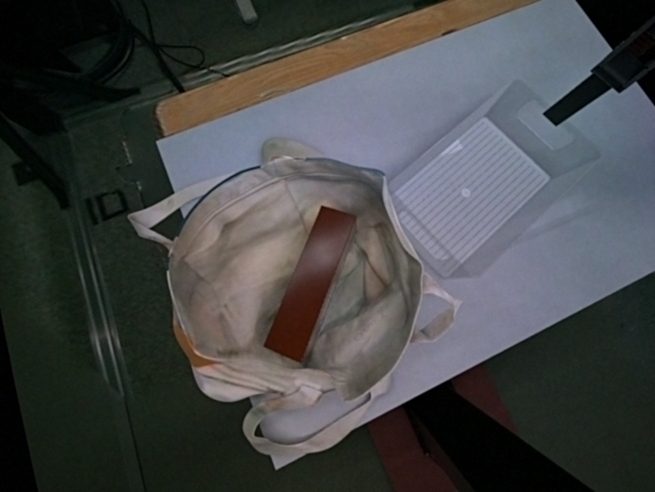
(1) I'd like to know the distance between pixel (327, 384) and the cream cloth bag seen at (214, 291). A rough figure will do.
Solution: about 0.18 m
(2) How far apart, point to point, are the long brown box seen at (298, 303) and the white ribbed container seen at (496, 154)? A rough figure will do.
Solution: about 0.39 m
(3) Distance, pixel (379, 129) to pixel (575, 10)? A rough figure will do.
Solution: about 0.45 m
